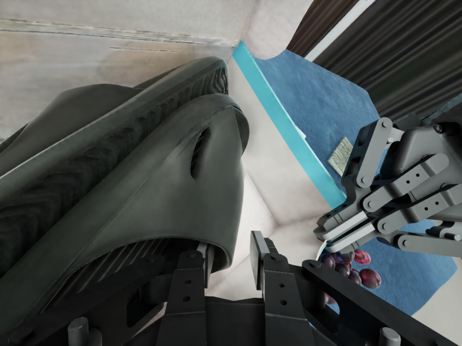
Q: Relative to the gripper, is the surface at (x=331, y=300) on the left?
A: no
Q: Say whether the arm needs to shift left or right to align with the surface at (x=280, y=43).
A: That's right.
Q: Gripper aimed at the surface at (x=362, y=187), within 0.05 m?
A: no
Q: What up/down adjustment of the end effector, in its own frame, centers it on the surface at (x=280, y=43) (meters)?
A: Estimate: 0.17 m up.
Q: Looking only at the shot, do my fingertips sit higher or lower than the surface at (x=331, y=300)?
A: In the shot, the fingertips appear higher than the surface at (x=331, y=300).
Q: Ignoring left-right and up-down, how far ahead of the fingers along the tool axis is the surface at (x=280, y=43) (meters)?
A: Something like 0.06 m.
